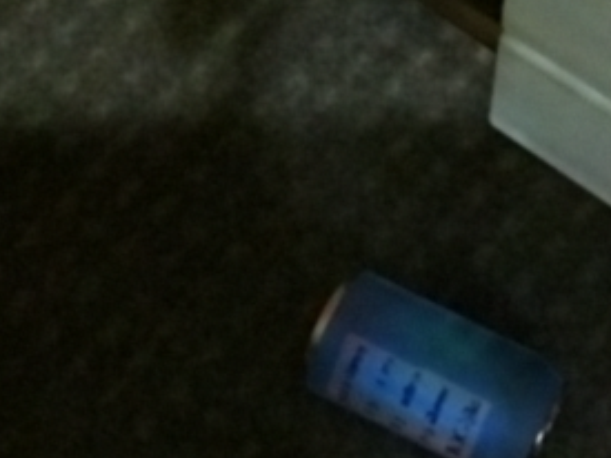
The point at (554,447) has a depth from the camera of 77 cm.
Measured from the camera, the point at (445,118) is 85 cm away.
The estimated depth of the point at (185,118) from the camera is 85 cm.
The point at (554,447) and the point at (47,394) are 26 cm apart.
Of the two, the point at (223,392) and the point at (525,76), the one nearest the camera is the point at (525,76).
